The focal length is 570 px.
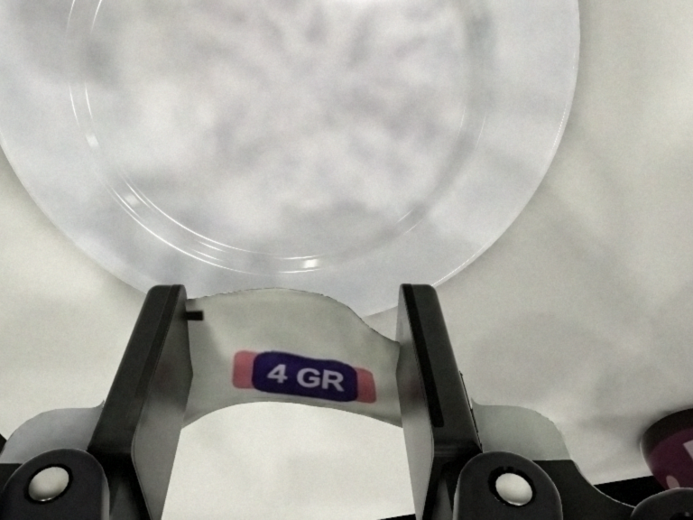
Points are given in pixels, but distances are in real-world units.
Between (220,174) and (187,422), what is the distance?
111mm

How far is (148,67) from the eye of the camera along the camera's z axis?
18.0 cm

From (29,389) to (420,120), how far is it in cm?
22.8

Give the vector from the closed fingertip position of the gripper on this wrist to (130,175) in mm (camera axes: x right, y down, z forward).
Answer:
(-69, -42, 90)

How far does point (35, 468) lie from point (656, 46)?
0.203 m

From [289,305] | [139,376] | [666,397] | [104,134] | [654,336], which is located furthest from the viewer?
[666,397]

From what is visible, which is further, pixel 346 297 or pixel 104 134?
pixel 346 297

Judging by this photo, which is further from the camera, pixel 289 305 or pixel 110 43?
pixel 110 43

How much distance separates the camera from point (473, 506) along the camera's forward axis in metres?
0.066

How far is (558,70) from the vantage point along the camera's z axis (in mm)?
177

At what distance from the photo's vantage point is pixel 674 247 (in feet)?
0.767

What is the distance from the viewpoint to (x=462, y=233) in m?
0.214

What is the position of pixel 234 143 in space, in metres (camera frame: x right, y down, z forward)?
(-0.040, -0.041, 0.197)

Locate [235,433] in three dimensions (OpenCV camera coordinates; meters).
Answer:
(-0.059, 0.092, 0.298)

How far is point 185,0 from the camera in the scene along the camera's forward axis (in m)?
0.169

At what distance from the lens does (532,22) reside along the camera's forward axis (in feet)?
0.557

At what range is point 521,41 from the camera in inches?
6.85

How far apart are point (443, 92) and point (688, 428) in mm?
213

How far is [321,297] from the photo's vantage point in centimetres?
10.2

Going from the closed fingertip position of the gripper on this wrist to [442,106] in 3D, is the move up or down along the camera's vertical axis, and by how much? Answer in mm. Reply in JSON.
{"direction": "up", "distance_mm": 63}

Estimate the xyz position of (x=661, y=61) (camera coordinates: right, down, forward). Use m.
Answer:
(0.102, -0.064, 0.189)

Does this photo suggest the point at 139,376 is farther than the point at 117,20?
No

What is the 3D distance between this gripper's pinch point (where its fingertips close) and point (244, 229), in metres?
0.112

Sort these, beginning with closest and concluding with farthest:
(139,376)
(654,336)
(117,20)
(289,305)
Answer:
(139,376), (289,305), (117,20), (654,336)

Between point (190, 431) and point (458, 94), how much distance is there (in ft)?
0.711

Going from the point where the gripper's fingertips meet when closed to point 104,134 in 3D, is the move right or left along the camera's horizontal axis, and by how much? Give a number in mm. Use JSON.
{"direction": "left", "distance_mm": 74}

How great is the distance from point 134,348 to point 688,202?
0.700ft
